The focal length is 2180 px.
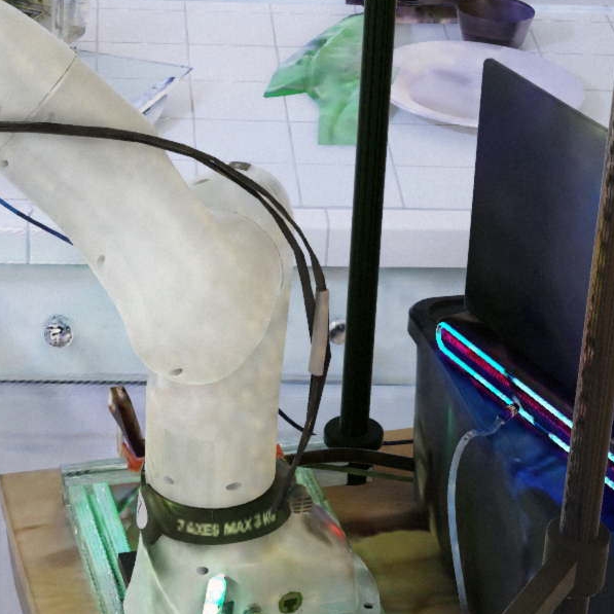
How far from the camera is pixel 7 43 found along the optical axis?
1.642 meters

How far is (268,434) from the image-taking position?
1788 millimetres

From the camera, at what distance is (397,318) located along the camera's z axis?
2.388m

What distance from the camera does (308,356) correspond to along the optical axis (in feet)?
7.890

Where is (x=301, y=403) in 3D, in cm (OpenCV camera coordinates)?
(-0.6, 10.8, 243.5)

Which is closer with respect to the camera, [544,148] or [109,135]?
[109,135]

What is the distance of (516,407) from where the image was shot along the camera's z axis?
1883mm

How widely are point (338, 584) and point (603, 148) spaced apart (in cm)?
43.8

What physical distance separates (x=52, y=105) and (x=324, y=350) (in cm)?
28.8

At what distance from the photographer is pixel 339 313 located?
93.72 inches

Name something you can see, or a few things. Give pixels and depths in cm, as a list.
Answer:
- dark round container [486,15]: 279.8 cm

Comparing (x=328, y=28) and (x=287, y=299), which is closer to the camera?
(x=287, y=299)

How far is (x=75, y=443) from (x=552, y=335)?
2.457 feet

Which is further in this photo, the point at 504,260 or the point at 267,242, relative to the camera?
the point at 504,260

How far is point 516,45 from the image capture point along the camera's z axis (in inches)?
107.97

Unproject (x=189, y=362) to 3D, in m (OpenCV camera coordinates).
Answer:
(-0.088, 0.042, 1.640)

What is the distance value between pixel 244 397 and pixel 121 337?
0.628m

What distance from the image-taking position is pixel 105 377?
240.1cm
